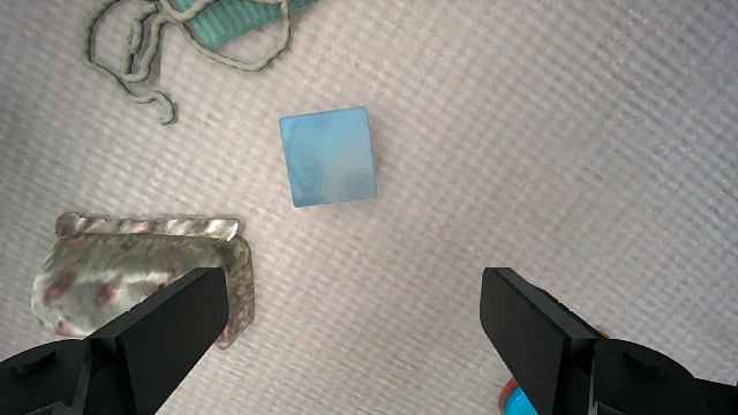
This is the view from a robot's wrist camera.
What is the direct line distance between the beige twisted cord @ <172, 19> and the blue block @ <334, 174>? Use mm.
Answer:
156 mm
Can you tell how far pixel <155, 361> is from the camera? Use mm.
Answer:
61 mm
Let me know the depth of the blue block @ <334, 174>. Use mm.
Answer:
155 mm
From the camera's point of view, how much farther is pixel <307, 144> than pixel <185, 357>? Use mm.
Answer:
82 mm
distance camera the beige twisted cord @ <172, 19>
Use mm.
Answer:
181 mm
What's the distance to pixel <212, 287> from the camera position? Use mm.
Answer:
83 mm
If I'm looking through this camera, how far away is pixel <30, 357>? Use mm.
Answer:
44 mm
